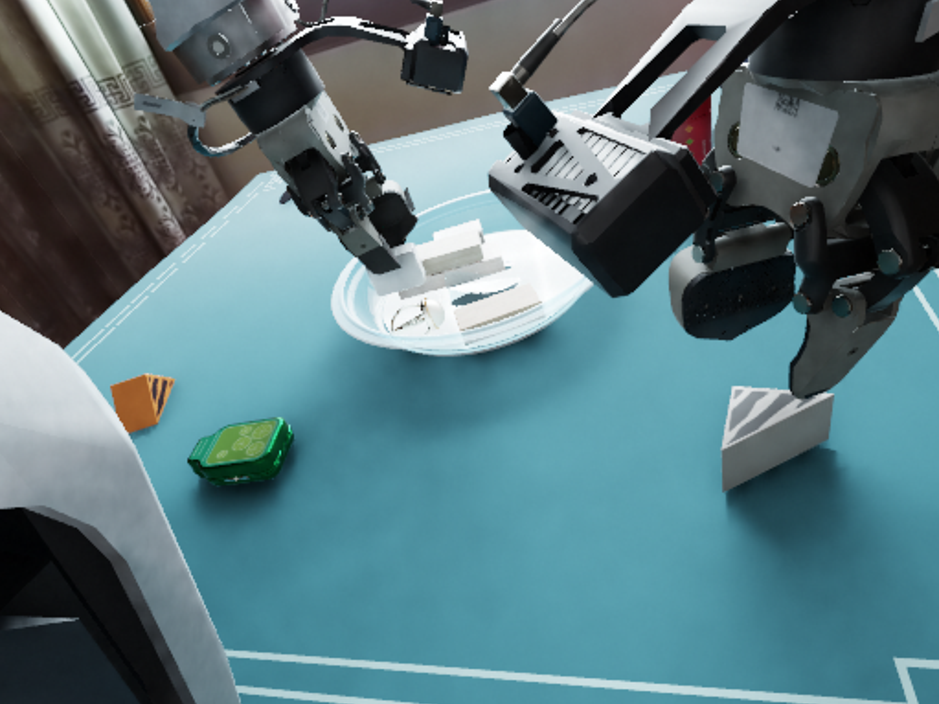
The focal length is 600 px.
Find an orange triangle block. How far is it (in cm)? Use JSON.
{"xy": [136, 408], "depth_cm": 46.7}
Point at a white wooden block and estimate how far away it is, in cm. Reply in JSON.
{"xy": [489, 265], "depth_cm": 48.3}
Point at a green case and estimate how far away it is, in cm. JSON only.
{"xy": [271, 445], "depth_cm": 37.5}
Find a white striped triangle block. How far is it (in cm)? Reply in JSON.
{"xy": [746, 447], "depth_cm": 26.8}
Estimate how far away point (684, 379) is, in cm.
34.8
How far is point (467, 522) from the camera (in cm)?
31.2
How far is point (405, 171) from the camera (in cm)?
75.7
